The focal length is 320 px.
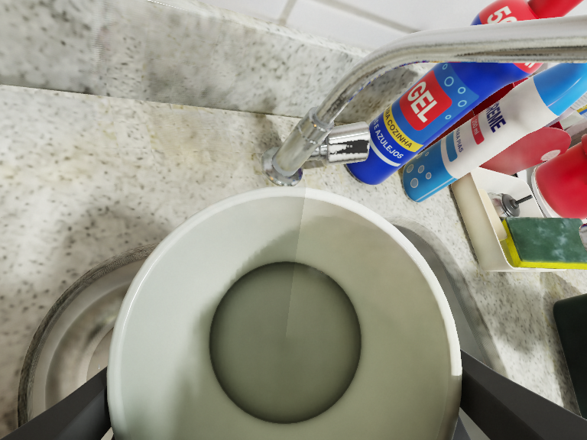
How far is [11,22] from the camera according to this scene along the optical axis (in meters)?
0.204

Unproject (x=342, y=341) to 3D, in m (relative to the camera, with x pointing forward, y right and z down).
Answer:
(0.156, 0.024, 0.059)

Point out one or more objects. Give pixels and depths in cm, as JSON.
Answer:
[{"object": "chrome faucet spout", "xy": [528, 48], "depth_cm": 13.6}, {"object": "chrome faucet handle", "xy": [355, 138], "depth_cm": 30.9}]

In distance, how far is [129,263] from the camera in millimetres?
254

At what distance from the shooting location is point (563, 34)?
12.5 cm

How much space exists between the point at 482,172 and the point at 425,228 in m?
0.150

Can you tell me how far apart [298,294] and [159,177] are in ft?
0.568

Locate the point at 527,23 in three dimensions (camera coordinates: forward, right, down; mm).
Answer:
(137, 100, -84)

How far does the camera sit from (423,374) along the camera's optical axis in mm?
84

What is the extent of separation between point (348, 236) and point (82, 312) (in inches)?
11.99

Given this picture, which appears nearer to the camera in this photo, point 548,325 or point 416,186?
point 416,186

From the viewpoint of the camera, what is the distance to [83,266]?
218 millimetres

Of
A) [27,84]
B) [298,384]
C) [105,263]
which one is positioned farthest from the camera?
[27,84]

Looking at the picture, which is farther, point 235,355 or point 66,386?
point 66,386

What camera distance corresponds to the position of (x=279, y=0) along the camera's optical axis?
0.256m

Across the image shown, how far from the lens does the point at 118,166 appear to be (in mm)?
257

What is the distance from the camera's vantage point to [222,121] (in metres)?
0.327

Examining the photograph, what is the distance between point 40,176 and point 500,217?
1.865ft
